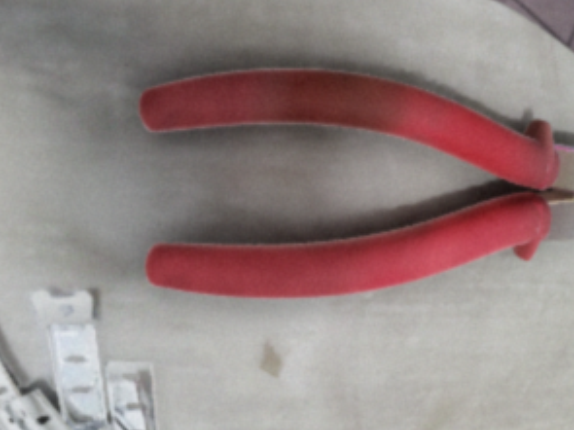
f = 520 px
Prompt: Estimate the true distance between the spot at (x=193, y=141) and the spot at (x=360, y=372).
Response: roughly 0.102 m

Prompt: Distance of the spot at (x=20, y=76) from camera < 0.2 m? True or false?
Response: true

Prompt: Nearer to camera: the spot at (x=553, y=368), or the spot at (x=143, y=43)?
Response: the spot at (x=143, y=43)

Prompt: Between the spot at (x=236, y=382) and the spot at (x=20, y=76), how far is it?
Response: roughly 0.124 m

